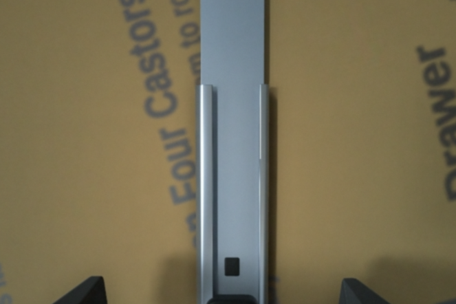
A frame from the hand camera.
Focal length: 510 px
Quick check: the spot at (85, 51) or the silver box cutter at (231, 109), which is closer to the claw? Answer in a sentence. Closer one's the silver box cutter at (231, 109).
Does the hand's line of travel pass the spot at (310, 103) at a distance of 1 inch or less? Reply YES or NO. NO.
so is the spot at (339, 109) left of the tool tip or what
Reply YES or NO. NO.
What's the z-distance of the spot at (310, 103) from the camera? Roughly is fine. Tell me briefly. Approximately 5 inches.
